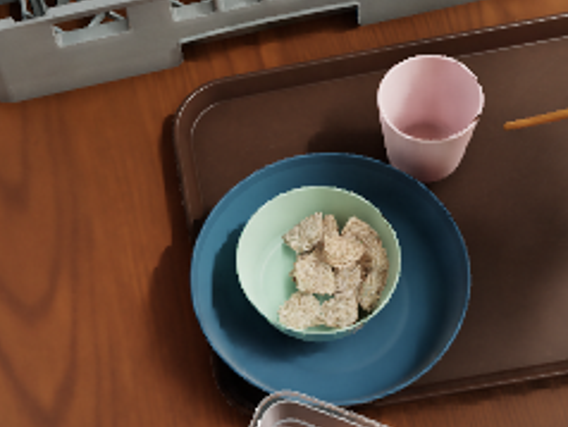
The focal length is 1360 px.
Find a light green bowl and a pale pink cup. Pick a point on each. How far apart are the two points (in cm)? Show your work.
Light green bowl: at (263, 230), depth ≈ 103.6 cm
Pale pink cup: at (442, 110), depth ≈ 106.7 cm
Difference across the image ≈ 17.2 cm
Depth difference = 106.7 - 103.6 = 3.1 cm
Distance = √(difference across the image² + depth difference²) = √(17.2² + 3.1²) = 17.5 cm
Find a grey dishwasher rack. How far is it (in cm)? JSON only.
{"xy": [249, 1], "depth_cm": 110.1}
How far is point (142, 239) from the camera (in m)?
1.090
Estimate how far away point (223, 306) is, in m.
1.037
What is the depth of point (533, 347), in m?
0.994
